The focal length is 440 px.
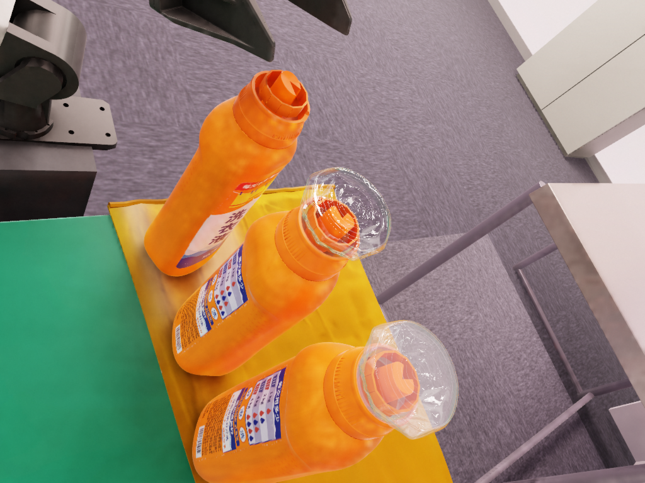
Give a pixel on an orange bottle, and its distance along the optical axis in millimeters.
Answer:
[206, 210], 388 millimeters

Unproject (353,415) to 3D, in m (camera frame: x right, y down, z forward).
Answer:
(0.018, 0.101, 0.254)

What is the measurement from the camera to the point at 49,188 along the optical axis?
0.519 meters

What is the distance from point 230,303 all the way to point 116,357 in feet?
0.551

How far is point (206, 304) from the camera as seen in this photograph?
0.390 metres

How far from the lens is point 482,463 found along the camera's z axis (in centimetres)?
163.4

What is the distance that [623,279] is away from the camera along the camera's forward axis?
3.672ft

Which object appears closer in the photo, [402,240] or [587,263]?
[587,263]

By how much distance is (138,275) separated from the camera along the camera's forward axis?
48.6cm

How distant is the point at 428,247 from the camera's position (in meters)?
2.048

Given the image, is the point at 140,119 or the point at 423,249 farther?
the point at 423,249

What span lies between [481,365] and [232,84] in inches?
62.31

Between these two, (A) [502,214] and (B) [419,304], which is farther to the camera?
(B) [419,304]

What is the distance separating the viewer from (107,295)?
0.461 m

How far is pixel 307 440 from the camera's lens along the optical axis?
27.0cm

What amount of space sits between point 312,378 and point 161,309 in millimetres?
266

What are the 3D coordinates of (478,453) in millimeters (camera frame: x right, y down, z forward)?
(583, 795, 1644)

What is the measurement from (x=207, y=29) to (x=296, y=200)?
40.2 centimetres
